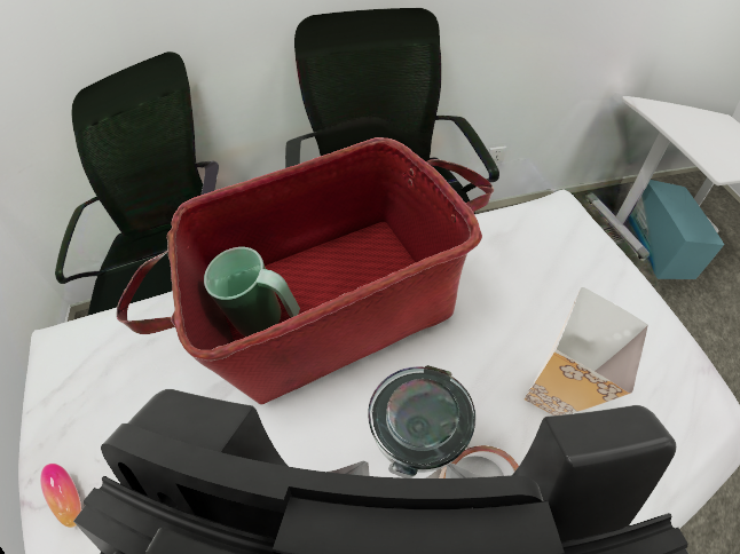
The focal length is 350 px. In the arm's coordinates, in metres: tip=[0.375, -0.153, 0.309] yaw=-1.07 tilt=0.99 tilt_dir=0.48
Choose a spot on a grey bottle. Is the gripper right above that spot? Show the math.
Grey bottle: at (425, 428)
Spot straight below the gripper: (402, 493)
Error right in the image ≈ 0.013 m
Error up in the image ≈ 0.038 m
Image right, in the arm's axes = (cos(yaw), sin(yaw)) = (cos(-1.07), sin(-1.07)) = (0.480, -0.877)
Image up, in the arm's axes = (-sin(yaw), cos(yaw)) = (0.877, 0.480)
Move = error right × image right + error up × image up = 0.013 × (0.480, -0.877) + 0.038 × (0.877, 0.480) = (0.040, 0.007) m
Goal = tip + move = (0.375, -0.153) + (0.040, 0.007) = (0.415, -0.146) m
Length of the move = √(0.040² + 0.007²) = 0.041 m
Lined up (within 0.02 m)? 0.041 ≥ 0.02, so no
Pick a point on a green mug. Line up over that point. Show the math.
Green mug: at (244, 306)
Spot straight below the gripper: (402, 493)
Error right in the image ≈ -0.210 m
Error up in the image ≈ 0.196 m
Image right, in the arm's axes = (cos(yaw), sin(yaw)) = (cos(-1.07), sin(-1.07)) = (0.480, -0.877)
Image up, in the arm's axes = (-sin(yaw), cos(yaw)) = (0.877, 0.480)
Move = error right × image right + error up × image up = -0.210 × (0.480, -0.877) + 0.196 × (0.877, 0.480) = (0.071, 0.278) m
Goal = tip + move = (0.375, -0.153) + (0.071, 0.278) = (0.446, 0.125) m
Length of the move = √(0.071² + 0.278²) = 0.287 m
Lined up already (within 0.02 m)? 0.287 ≥ 0.02, so no
